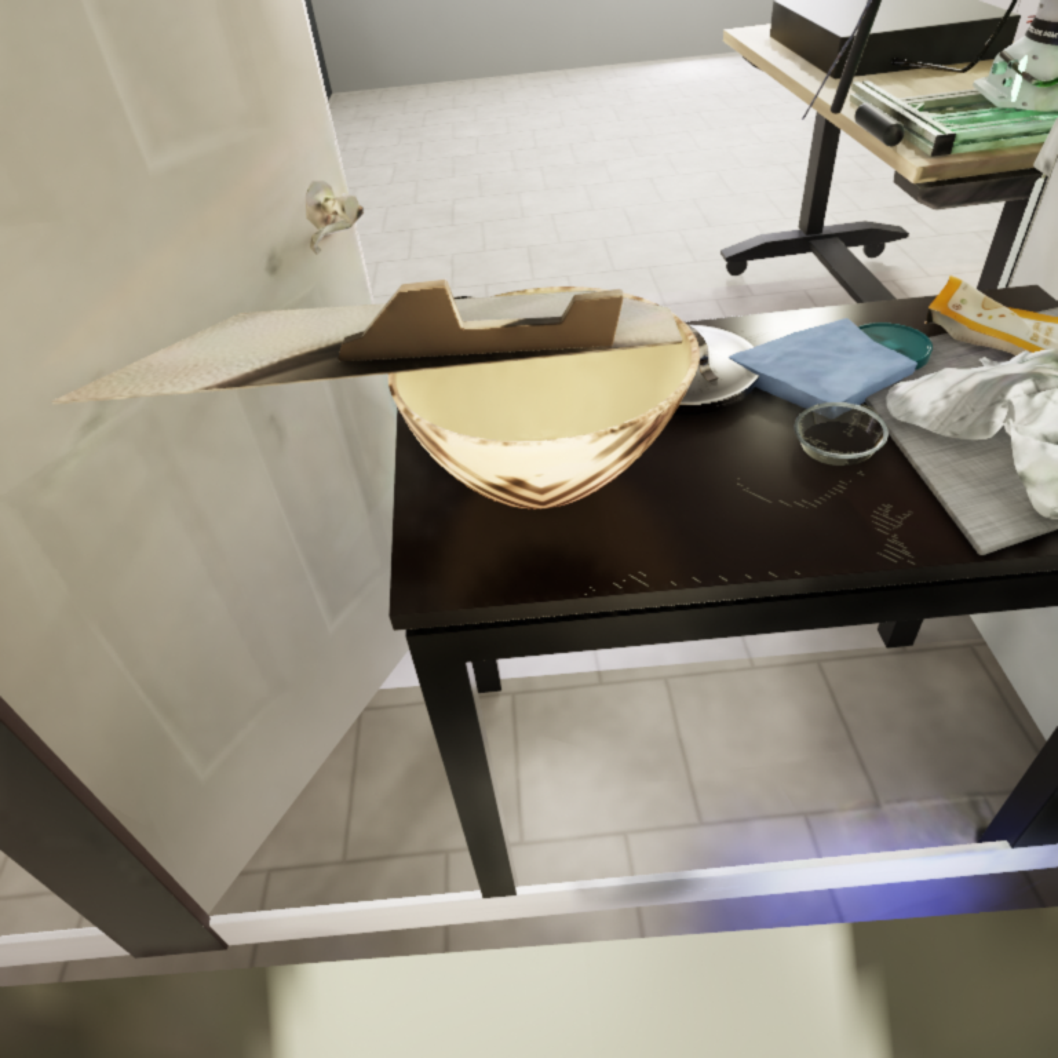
Any idea how wide the small clear container is (inches)? Tell me briefly.
That'd be about 3.8 in.

camera to the orange packet distance pls
(in inches) Tell me briefly.
35.9 in.

How far does the orange packet seen at (1011, 332) sit from the teal disc seen at (918, 343) (inches)? Tell me briefly.
~3.9 in

What distance separates the blue cloth from the camera (inches)? Tell me briefly.
Looks like 36.2 in.

